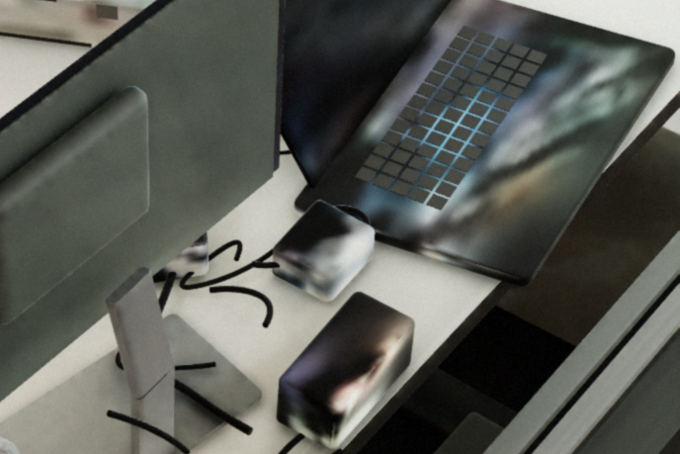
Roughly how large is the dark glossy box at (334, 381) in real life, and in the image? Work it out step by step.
Physical size ≈ 14.2 cm
Opposite edges: (293, 430), (397, 310)
Size in the image = √((397 − 293)² + (430 − 310)²) = 159 px
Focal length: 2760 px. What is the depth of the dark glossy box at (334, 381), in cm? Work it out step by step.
Distance from the camera = focal length × physical size / size in the image = 2760 × 14.2 / 159 = 246.5 cm
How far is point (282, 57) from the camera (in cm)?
241.7
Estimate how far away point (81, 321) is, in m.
2.387
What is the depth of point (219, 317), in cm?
255.5
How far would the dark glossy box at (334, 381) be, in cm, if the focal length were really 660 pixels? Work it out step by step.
Distance from the camera = focal length × physical size / size in the image = 660 × 14.2 / 159 = 58.9 cm
